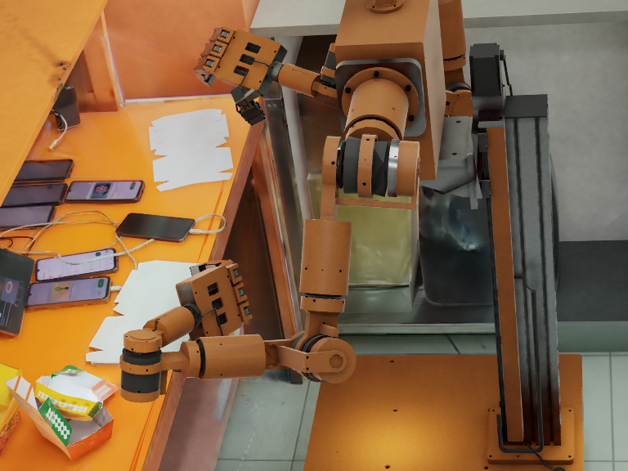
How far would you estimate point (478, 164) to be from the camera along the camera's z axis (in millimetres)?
2927

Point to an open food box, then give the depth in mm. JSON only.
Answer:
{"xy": [81, 388], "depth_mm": 2785}

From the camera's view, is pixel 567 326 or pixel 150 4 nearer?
pixel 150 4

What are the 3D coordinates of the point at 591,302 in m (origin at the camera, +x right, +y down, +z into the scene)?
(0.757, 0.184, 4.182)

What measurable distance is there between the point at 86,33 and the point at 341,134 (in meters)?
0.855

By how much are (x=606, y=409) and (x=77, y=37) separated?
1638 millimetres

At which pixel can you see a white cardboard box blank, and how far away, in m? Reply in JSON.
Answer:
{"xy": [190, 140], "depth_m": 3.580}

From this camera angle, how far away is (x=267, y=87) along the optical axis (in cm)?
329.5

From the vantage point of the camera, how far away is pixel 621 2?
137.73 inches

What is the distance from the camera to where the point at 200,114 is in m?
3.674

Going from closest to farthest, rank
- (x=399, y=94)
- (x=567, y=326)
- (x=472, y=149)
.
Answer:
(x=399, y=94) < (x=472, y=149) < (x=567, y=326)

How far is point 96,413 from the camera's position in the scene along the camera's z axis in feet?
8.874

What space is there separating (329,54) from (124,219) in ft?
1.902

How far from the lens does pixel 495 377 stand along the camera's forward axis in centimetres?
361.1

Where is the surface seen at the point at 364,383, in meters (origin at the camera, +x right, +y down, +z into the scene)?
(0.120, 0.351, 3.652)

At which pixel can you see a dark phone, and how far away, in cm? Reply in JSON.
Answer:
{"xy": [20, 198], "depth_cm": 345.1}

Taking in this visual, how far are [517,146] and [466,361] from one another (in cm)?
85.8

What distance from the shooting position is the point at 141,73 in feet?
12.234

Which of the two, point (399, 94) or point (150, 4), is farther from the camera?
point (150, 4)

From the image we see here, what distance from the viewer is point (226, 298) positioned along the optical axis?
2743 mm
